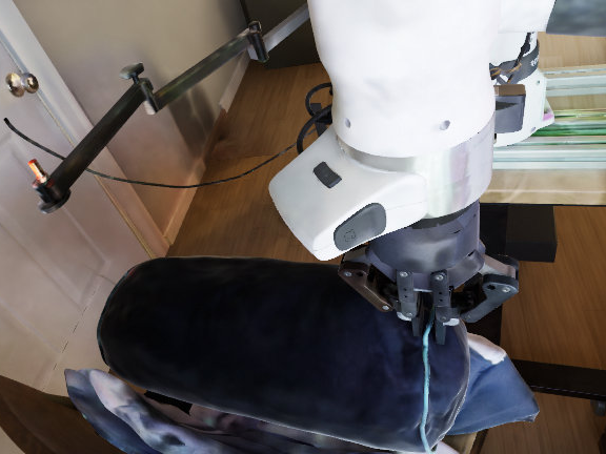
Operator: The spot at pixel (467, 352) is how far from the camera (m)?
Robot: 0.435 meters
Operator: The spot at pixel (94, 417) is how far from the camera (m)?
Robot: 0.519 meters
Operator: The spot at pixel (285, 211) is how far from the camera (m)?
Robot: 0.269 meters
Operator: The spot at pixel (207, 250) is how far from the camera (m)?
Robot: 1.970 meters
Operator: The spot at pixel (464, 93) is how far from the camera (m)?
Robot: 0.221 meters
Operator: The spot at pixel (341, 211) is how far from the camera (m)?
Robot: 0.247 meters
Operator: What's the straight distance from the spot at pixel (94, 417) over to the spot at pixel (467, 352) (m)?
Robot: 0.388 meters
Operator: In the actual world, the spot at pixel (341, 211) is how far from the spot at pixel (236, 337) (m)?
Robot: 0.270 meters
